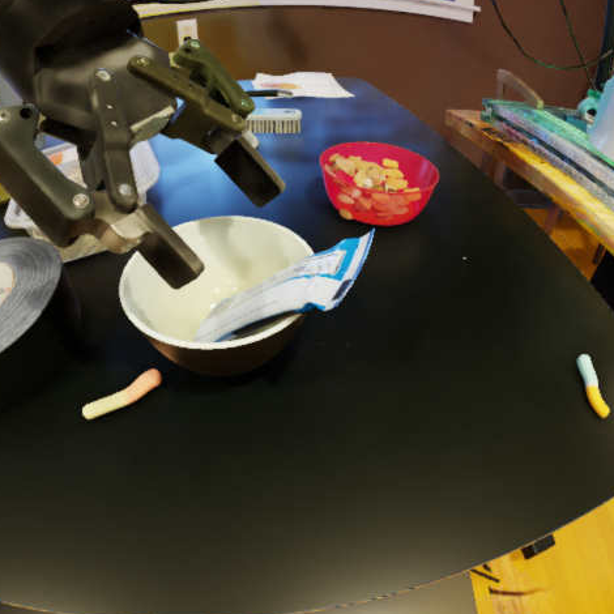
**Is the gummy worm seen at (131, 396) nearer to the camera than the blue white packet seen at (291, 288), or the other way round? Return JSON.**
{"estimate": "blue white packet"}

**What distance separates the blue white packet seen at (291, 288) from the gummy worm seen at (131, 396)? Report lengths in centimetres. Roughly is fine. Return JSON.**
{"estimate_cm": 12}

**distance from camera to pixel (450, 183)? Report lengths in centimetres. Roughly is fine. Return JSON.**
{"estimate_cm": 46}

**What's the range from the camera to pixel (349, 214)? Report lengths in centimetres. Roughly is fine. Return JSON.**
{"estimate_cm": 37}

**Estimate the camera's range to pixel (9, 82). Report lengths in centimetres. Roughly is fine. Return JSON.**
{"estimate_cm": 13}

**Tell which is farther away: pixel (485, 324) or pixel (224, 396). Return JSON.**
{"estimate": "pixel (485, 324)"}

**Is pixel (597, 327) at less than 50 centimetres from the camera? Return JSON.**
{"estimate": true}

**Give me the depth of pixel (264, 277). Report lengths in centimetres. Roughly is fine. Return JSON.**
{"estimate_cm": 27}

